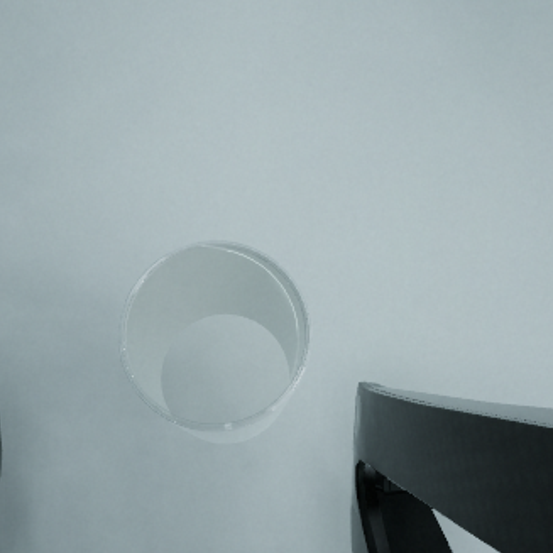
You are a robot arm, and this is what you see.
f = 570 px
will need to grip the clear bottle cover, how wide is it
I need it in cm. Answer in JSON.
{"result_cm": 2}
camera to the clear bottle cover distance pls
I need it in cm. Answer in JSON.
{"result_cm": 7}
